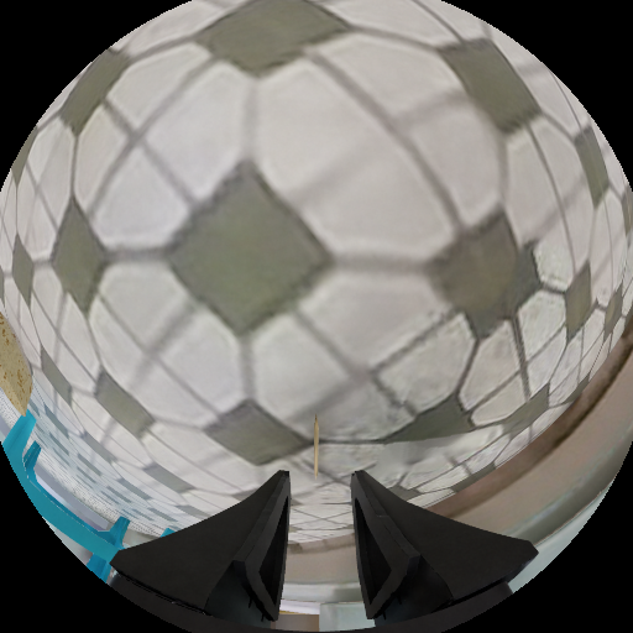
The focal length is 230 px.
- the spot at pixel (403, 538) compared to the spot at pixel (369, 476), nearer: The spot at pixel (403, 538).
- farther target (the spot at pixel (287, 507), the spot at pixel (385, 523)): The spot at pixel (287, 507).
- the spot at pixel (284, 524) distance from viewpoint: 6.5 cm.
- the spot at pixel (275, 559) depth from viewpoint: 5.1 cm.
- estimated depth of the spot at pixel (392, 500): 5.3 cm.
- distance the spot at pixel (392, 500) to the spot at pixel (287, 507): 4.5 cm.
